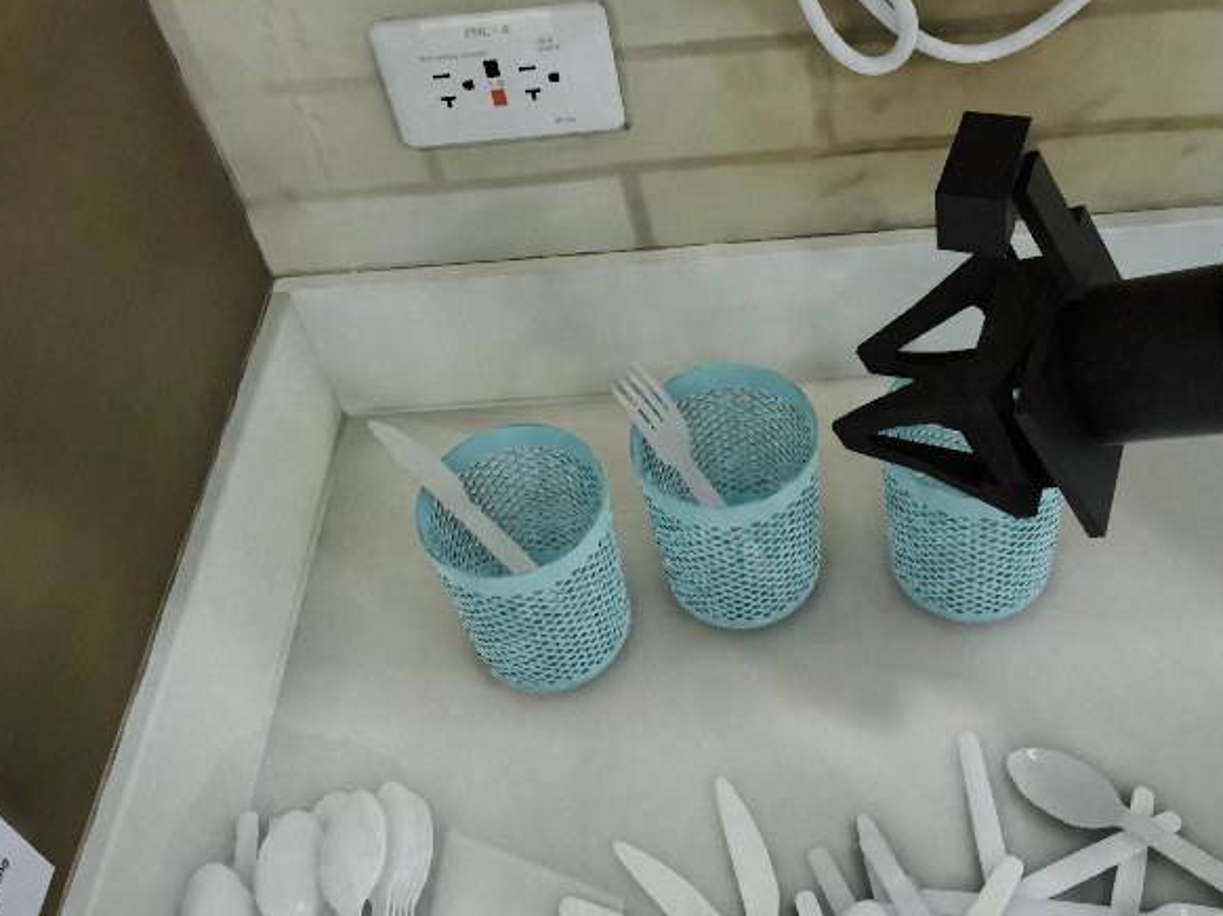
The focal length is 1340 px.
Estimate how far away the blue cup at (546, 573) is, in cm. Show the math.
Physical size: about 13.6 cm
Edge pixels: (477, 435), (597, 674)
Apparent size = sqrt((597 - 477)^2 + (674 - 435)^2) = 267 px
Distance from the camera = focal length * physical size / apparent size = 1340 * 13.6 / 267 = 68.3 cm
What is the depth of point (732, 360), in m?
0.798
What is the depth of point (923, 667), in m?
0.665
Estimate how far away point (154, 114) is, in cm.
64.6
